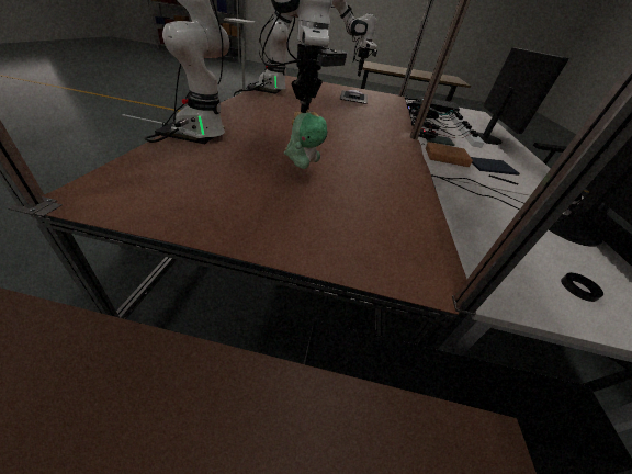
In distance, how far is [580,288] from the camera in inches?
31.04

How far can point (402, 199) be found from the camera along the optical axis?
3.366 ft

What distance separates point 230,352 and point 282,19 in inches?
81.97

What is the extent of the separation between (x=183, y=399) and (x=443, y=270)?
2.202 ft

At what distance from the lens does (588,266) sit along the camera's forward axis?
87.5cm

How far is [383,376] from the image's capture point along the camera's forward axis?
0.604 m

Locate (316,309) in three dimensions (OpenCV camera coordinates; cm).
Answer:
(-0.4, 40.0, 147.9)

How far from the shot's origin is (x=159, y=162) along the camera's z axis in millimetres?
982

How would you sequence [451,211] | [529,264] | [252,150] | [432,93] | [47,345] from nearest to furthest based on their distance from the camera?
[47,345]
[529,264]
[451,211]
[252,150]
[432,93]

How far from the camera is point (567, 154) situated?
1.410 feet

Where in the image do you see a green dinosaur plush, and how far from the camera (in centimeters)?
(312, 137), 88.3 centimeters

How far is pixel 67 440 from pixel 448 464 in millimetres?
554

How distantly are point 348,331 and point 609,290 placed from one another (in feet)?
2.531

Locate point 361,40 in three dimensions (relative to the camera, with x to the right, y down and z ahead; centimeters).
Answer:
(30.7, -136.9, 188.7)

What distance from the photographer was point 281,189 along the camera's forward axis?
3.148 feet

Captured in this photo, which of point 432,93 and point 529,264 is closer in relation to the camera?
point 529,264

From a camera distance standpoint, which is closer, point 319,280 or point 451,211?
point 319,280

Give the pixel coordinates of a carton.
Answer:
[450,153]

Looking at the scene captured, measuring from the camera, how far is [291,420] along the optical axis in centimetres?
42.7
